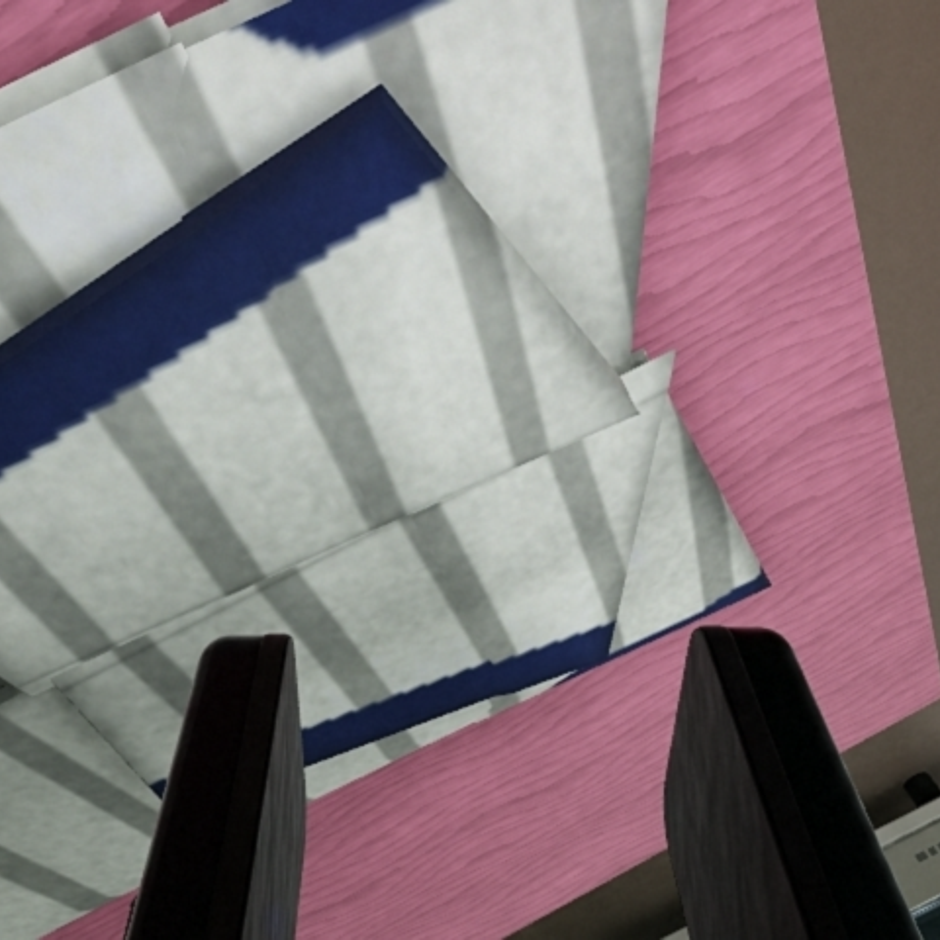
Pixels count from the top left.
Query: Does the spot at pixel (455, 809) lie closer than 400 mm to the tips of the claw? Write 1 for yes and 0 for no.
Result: 1
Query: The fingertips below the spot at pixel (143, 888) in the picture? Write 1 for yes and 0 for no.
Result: 0.
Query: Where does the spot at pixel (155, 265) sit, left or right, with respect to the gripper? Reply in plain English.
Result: For the spot at pixel (155, 265), it's left.
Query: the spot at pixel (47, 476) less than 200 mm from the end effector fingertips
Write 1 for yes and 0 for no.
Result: 1
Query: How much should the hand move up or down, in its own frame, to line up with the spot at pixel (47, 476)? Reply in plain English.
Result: In gripper coordinates, the vertical correction needed to align with the spot at pixel (47, 476) is 17 mm down.
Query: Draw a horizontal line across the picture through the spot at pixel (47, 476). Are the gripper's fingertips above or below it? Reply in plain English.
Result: In the picture, the gripper's fingertips are below the spot at pixel (47, 476).
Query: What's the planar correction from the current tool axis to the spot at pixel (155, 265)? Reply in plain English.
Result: The gripper should go 37 mm to the left and 14 mm up.
